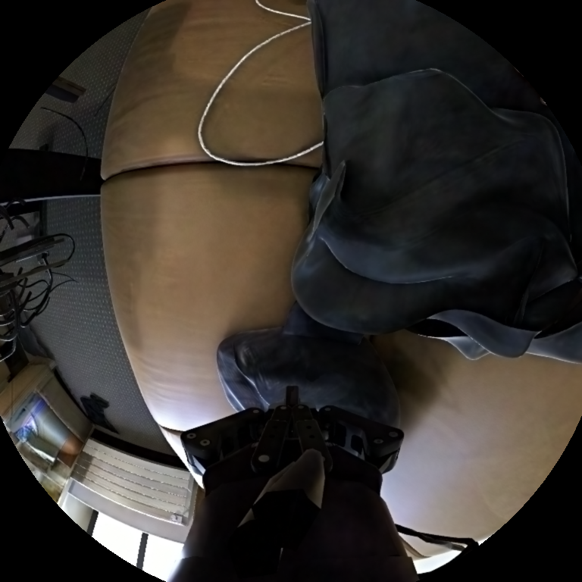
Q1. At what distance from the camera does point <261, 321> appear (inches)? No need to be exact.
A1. About 13 in from the camera.

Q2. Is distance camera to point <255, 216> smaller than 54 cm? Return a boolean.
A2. true

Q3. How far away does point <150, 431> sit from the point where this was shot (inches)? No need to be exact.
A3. 44 in.

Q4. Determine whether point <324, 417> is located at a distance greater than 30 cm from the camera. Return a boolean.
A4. false

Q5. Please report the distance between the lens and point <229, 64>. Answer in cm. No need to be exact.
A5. About 18 cm.

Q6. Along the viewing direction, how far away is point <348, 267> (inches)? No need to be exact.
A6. It's 8 in away.

